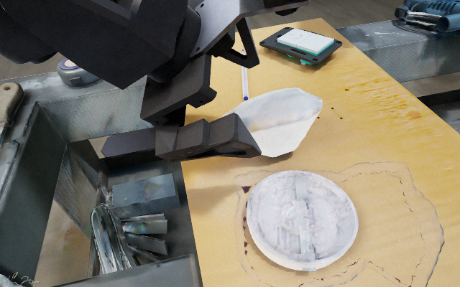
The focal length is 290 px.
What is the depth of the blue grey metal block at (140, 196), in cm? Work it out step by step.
Actual size ≈ 13.9 cm
Opposite edges: (112, 203), (177, 189)
Size in the image = √((177 - 112)² + (203 - 189)²) = 66 px
Depth = focal length · actual size / size in the image = 290 · 13.9 / 66 = 61.1 cm
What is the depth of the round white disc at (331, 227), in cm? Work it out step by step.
Actual size ≈ 17.4 cm
Opposite edges: (235, 232), (439, 222)
Size in the image = √((439 - 235)² + (232 - 222)²) = 204 px
Depth = focal length · actual size / size in the image = 290 · 17.4 / 204 = 24.7 cm
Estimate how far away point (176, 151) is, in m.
0.20
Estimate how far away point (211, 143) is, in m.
0.19
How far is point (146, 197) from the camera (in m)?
0.62
